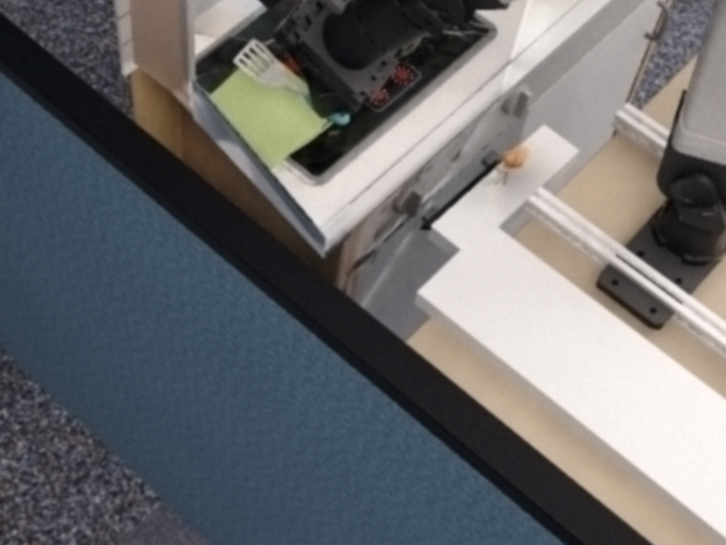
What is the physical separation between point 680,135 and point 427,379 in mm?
288

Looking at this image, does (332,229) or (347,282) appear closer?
(332,229)

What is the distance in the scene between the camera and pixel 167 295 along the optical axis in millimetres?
1136

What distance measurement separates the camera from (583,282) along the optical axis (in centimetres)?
115.4

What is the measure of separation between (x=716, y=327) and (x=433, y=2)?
0.374m

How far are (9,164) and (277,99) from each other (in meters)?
0.260

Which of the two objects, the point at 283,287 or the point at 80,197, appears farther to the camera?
the point at 80,197

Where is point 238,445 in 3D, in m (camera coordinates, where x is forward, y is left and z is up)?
(1.260, 0.117, -0.163)

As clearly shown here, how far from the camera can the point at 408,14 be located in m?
1.015

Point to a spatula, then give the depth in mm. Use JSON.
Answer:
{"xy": [275, 72], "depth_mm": 1256}

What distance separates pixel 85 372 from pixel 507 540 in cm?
65.7

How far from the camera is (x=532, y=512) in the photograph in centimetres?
90.7

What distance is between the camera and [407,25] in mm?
1043

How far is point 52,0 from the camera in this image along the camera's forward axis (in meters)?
2.023

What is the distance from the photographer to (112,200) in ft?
3.554

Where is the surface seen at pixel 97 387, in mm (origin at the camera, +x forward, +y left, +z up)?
(1479, 295, -127)

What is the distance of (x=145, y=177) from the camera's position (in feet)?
3.303

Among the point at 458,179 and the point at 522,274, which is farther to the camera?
the point at 458,179
